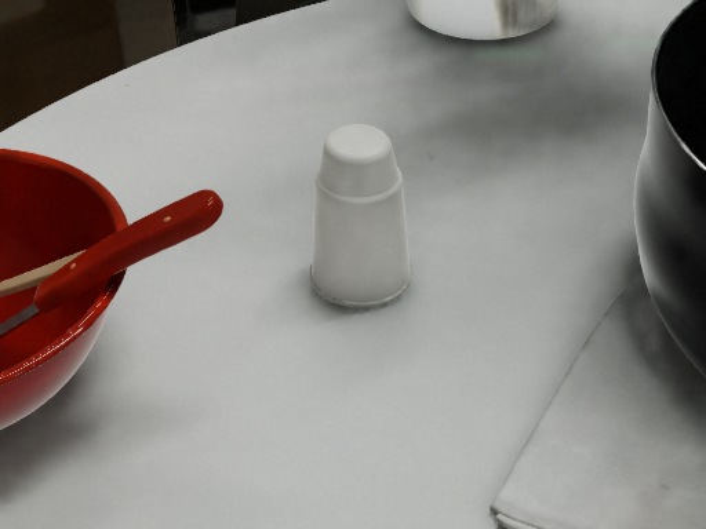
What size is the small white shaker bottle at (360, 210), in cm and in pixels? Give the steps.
Actual size: about 7.8 cm
Opposite edges: (360, 123), (360, 307)
Size in the image = 307 - 123 = 184 px
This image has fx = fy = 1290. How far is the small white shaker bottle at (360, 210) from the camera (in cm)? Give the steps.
Distance from the camera = focal length * actual size / size in the image = 1290 * 7.8 / 184 = 54.7 cm
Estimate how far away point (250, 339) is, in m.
0.538
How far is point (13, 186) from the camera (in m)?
0.554
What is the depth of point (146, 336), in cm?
54.1
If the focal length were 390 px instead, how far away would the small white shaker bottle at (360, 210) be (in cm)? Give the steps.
Distance from the camera = focal length * actual size / size in the image = 390 * 7.8 / 184 = 16.5 cm
